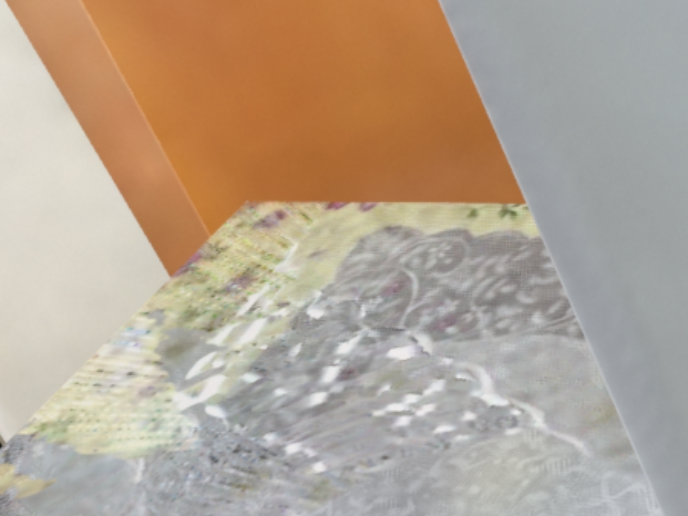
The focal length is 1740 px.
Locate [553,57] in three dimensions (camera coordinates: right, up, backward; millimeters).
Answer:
(31, 29, -257)

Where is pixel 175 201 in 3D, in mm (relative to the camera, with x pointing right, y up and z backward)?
(-108, 36, -1116)

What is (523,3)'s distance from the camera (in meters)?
0.25

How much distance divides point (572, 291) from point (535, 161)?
30mm

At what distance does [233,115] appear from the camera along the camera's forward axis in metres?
1.15

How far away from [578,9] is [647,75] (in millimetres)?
14

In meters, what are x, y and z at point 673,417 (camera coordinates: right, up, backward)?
(0.055, -0.027, -0.294)

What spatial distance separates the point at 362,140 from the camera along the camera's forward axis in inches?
46.87

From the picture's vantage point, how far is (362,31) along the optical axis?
116.4 cm

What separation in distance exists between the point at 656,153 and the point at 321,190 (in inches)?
36.84

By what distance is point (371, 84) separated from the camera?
1.18 m

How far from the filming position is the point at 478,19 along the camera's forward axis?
0.859ft

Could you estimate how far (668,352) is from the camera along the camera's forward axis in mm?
284

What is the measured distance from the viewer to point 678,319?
10.93 inches

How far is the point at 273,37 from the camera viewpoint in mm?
1142

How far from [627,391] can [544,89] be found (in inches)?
2.50
